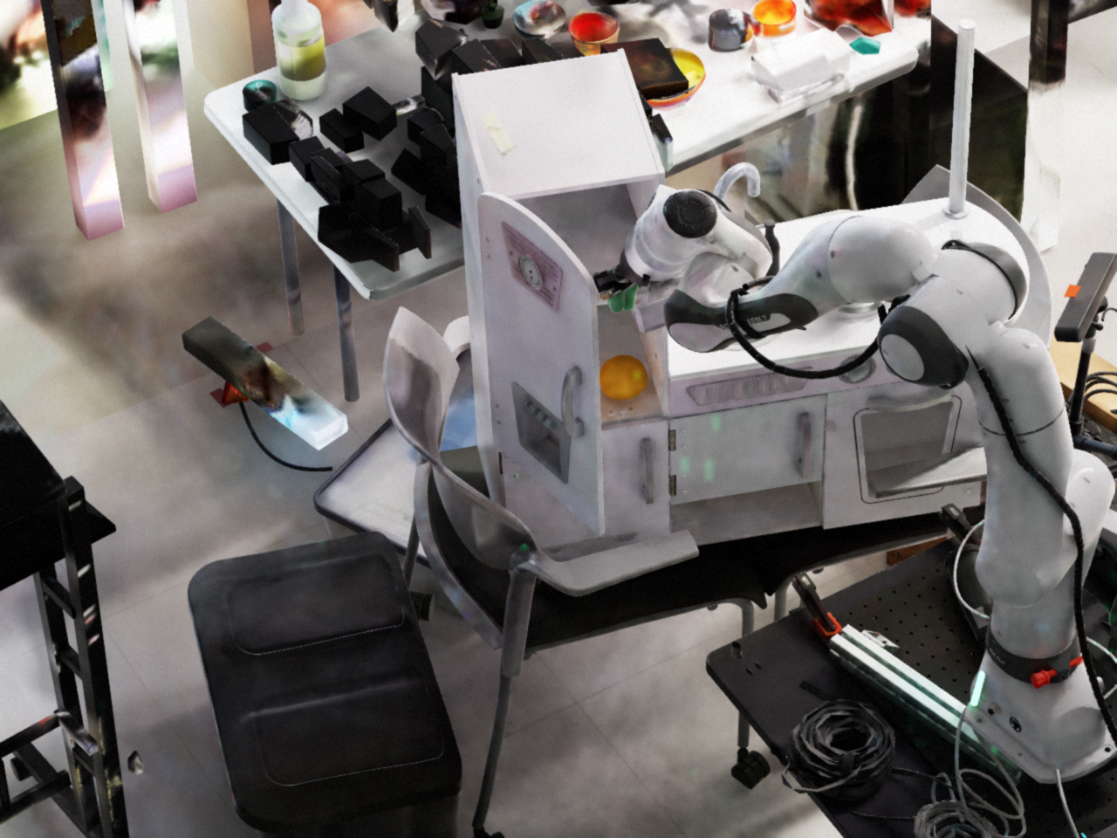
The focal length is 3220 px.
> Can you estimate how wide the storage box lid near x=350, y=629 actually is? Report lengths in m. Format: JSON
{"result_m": 0.35}
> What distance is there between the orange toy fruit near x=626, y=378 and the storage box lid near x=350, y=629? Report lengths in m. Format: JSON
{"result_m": 0.72}
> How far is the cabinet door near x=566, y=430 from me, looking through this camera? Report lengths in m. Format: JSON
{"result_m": 4.52}
